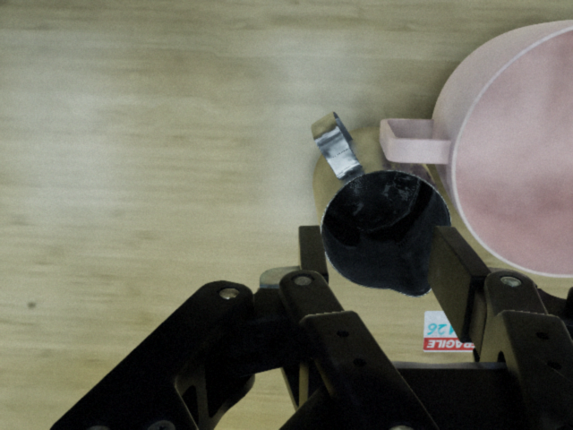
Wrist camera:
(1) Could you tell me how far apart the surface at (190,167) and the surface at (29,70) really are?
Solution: approx 11.9cm
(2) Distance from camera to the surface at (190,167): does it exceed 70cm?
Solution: Nope.
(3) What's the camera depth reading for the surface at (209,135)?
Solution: The surface at (209,135) sits about 32.8cm away.
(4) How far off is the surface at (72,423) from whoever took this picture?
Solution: Close to 7.9cm.
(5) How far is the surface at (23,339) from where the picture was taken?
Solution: It's roughly 40.0cm from the lens.
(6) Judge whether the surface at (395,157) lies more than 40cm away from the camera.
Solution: Nope.
